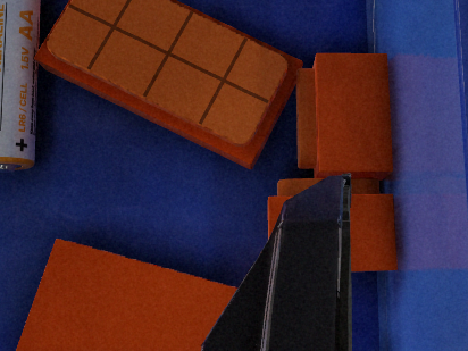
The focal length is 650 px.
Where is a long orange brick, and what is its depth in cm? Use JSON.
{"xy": [143, 65], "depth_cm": 16.8}
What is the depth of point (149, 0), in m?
0.171
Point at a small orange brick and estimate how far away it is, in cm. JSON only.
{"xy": [328, 124], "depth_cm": 16.7}
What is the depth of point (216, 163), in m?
0.179
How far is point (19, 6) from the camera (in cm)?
17.0
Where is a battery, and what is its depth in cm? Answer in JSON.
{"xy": [11, 70], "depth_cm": 16.6}
